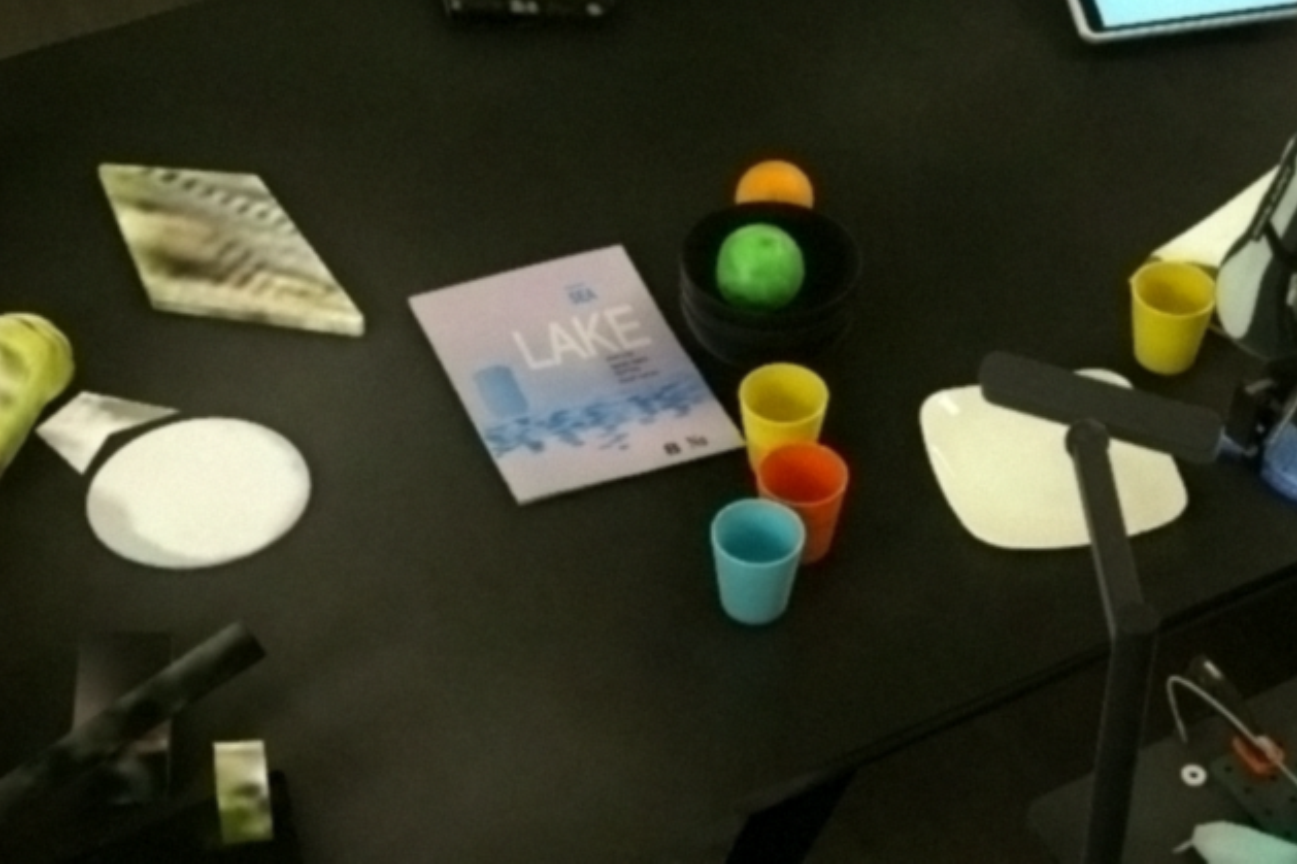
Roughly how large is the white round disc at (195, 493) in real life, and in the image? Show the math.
True span ≈ 19.0 cm
Edges: (89, 493), (308, 493)
Span in pixels = 308 - 89 = 219 px
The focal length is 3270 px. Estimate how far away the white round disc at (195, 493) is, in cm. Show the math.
Depth = focal length * true span / span in pixels = 3270 * 19.0 / 219 = 283.7 cm
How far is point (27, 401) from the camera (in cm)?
285.2
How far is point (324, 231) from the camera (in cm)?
314.9
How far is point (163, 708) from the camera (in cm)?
255.9
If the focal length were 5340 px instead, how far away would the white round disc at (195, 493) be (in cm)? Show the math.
Depth = focal length * true span / span in pixels = 5340 * 19.0 / 219 = 463.3 cm
